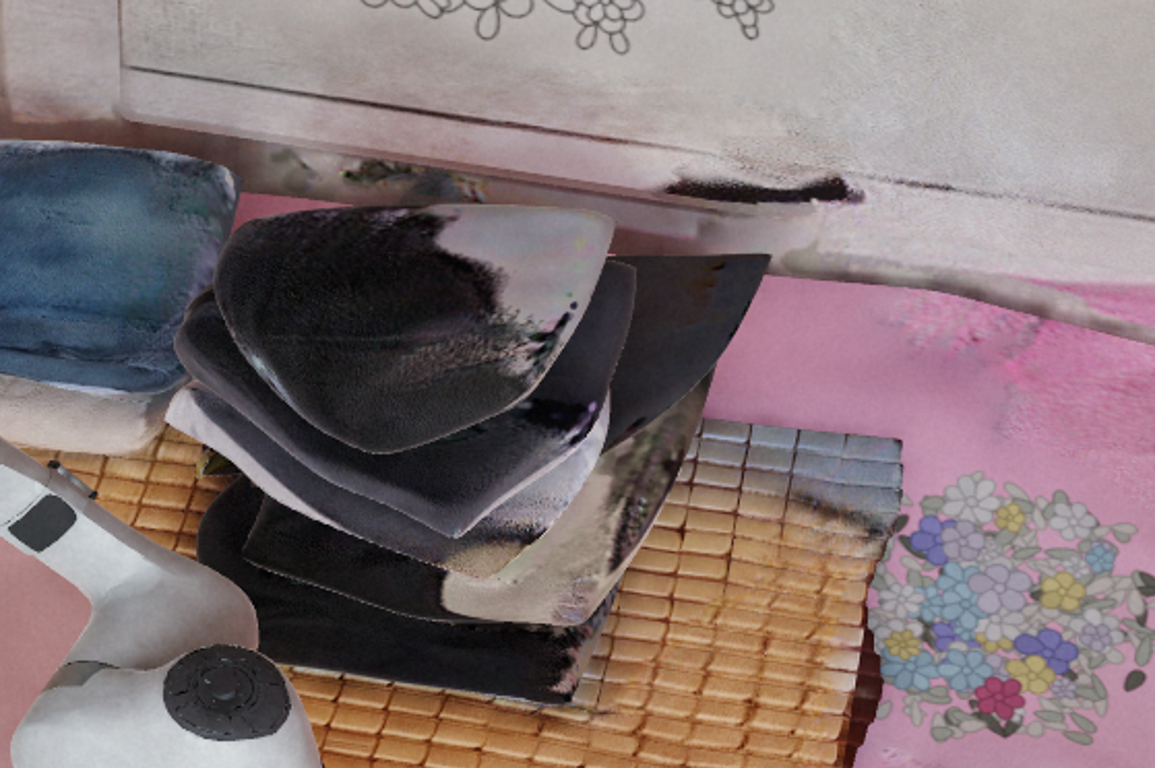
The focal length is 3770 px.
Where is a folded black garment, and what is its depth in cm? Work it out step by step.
Position in the image: (377, 331)
Edge pixels: (229, 329), (573, 329)
Apparent span = 573 - 229 = 344 px
Physical span ≈ 23.7 cm
Depth = focal length * physical span / apparent span = 3770 * 23.7 / 344 = 259.7 cm
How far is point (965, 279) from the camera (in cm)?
296.0
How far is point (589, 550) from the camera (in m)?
2.655
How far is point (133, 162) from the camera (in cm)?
291.7
